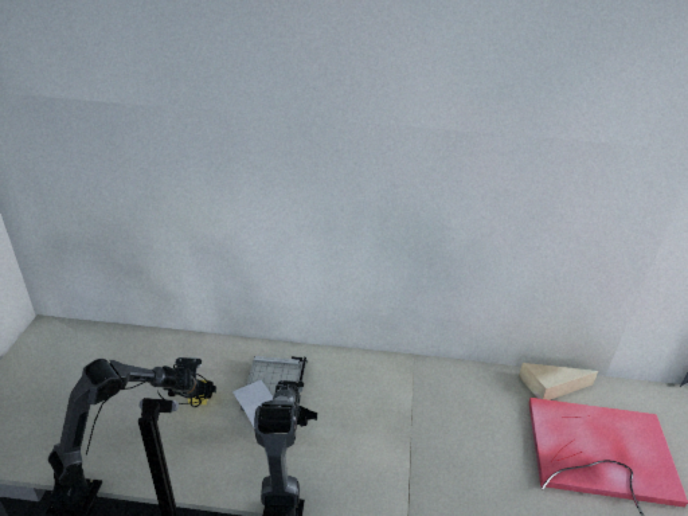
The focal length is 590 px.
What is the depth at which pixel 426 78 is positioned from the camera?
1.624 metres

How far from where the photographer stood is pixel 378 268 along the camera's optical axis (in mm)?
2078

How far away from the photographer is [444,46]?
1570 millimetres

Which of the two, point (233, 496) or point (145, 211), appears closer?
point (233, 496)

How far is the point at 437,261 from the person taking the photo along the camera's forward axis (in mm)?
2032

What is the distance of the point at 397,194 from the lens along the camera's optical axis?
1.868 metres

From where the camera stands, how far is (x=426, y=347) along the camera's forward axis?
221.3cm

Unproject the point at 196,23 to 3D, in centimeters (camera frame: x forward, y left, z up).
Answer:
(160.9, 39.8, 63.5)

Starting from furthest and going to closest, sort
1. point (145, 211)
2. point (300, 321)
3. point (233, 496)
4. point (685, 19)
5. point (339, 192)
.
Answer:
point (300, 321) > point (145, 211) > point (339, 192) > point (233, 496) > point (685, 19)

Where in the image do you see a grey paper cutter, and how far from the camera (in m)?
[268,374], 2.074 m

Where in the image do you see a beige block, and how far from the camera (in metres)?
[573, 380], 2.063 metres

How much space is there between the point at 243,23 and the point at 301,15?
160 millimetres

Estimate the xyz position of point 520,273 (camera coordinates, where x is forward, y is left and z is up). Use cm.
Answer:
(202.0, -60.1, -5.3)

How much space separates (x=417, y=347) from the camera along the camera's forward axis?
2.216m

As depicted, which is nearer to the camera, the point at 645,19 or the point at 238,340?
the point at 645,19

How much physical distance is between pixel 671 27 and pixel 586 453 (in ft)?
4.103

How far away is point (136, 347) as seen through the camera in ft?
7.228

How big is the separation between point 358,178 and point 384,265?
0.367m

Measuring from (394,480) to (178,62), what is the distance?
4.514 feet
